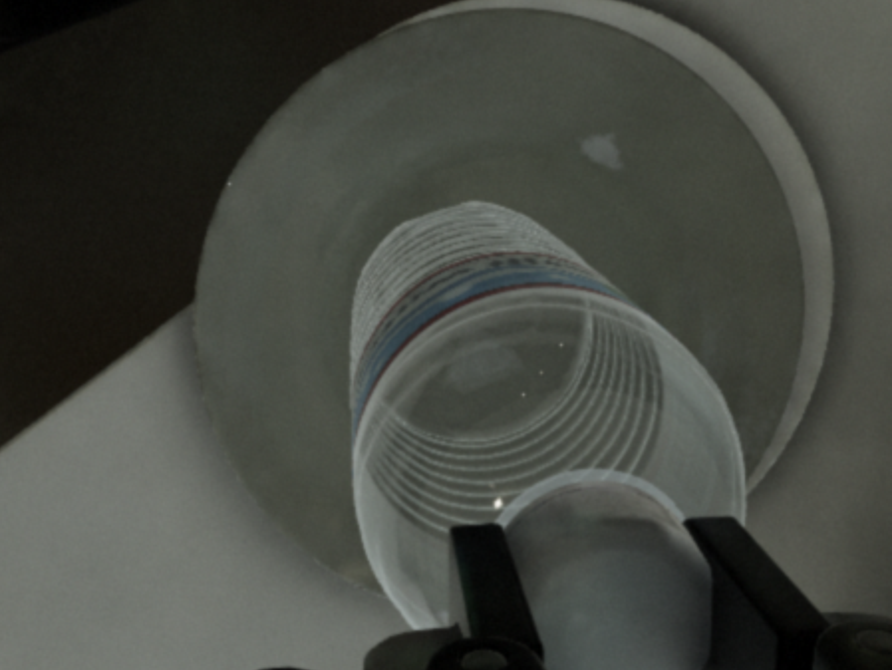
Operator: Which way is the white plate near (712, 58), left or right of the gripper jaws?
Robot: Right.
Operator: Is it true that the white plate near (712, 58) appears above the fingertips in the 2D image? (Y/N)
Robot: Y.
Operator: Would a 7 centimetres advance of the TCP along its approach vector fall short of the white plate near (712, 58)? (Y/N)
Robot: Y.
